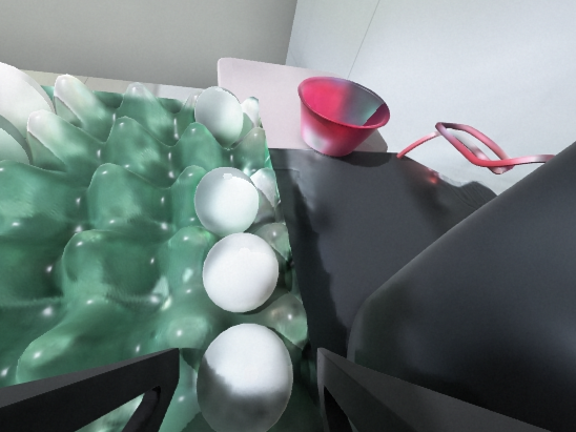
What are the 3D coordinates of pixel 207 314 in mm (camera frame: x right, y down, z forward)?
(-41, 50, 114)

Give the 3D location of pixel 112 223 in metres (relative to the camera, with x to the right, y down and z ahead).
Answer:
(-0.114, 0.005, 0.146)

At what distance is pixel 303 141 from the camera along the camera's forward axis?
1.252ft

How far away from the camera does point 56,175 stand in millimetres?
152

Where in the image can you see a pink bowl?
[346,114]

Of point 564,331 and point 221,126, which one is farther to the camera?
point 221,126

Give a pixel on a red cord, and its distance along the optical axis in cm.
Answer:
(472, 151), 31.5 cm

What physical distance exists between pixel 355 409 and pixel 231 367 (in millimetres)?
52

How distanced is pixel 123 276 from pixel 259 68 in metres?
0.512

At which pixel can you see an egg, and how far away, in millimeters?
(260, 378), 84 millimeters

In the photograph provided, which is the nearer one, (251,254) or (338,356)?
(338,356)

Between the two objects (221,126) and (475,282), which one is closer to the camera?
(475,282)

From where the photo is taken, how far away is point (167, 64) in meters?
1.551

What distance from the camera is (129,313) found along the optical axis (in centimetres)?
12.6

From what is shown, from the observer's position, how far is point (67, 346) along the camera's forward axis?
90 millimetres

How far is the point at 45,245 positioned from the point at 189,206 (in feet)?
0.273

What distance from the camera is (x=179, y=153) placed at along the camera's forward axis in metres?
0.189

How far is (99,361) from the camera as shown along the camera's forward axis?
0.099 metres

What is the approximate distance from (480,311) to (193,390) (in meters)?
0.125

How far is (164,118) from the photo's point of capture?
21.4 centimetres
